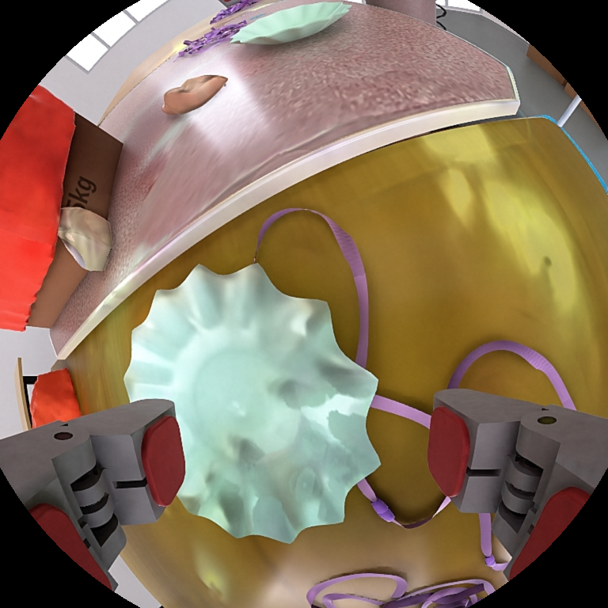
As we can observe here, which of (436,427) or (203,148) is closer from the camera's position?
(436,427)

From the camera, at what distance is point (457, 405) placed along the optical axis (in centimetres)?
6.6

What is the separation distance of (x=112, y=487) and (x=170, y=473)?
0.081ft

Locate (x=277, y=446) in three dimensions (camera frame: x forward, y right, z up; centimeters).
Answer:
(14.1, -1.8, -9.7)

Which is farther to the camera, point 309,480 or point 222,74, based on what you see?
point 222,74

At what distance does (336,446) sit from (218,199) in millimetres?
184

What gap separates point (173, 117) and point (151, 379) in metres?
0.329

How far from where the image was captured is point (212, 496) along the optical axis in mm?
128

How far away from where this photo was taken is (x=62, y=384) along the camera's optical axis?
244 millimetres

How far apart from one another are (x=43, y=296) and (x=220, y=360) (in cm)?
33.7

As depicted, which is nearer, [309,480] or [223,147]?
[309,480]

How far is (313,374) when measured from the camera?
130 millimetres

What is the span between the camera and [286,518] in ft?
0.355

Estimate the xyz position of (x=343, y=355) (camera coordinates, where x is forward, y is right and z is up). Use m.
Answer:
(0.107, 0.018, -0.024)

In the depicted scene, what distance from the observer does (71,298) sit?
24.0cm

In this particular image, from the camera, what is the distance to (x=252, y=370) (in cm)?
15.4

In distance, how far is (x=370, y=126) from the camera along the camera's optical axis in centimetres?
13.2
